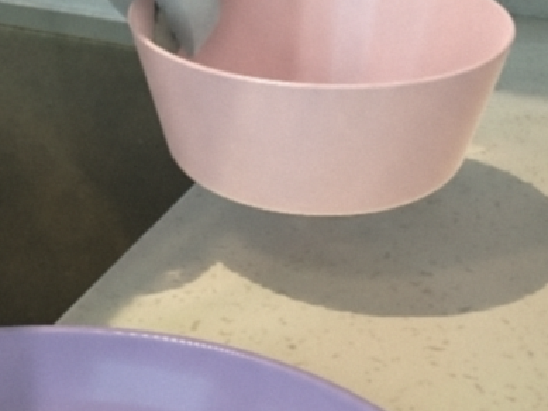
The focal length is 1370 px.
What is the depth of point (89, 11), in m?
0.640
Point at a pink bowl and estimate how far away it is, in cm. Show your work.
Location: (310, 114)
Opposite edges: (149, 86), (494, 86)
Apparent size = 494 - 149 = 345 px
Real size ~ 9.9 cm
Distance = focal length * real size / apparent size = 1370 * 9.9 / 345 = 39.3 cm
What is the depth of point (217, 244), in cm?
43.4
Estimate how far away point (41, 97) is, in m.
0.663
